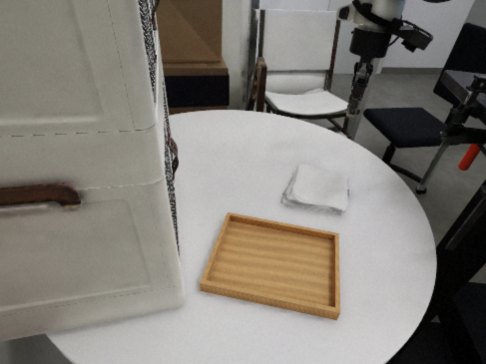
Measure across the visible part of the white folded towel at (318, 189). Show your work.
Real size ≈ 15.3 cm
Edge pixels: (288, 183), (349, 195)
Apparent size = √((349 − 288)² + (195 − 183)²) = 62 px
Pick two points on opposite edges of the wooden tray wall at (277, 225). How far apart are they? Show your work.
Real size ≈ 22.2 cm
Edge pixels: (230, 216), (334, 236)
Apparent size = √((334 − 230)² + (236 − 216)²) = 106 px
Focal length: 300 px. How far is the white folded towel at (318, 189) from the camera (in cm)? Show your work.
Depth = focal length × real size ÷ apparent size = 300 × 15.3 ÷ 62 = 74.0 cm
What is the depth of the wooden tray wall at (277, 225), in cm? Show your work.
Depth = focal length × real size ÷ apparent size = 300 × 22.2 ÷ 106 = 62.8 cm
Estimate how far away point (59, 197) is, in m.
0.301
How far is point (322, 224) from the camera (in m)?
0.675
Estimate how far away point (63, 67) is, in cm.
23.5
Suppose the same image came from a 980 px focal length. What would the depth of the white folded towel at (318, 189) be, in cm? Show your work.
Depth = focal length × real size ÷ apparent size = 980 × 15.3 ÷ 62 = 241.8 cm
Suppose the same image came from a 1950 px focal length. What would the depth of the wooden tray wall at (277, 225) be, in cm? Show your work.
Depth = focal length × real size ÷ apparent size = 1950 × 22.2 ÷ 106 = 408.4 cm
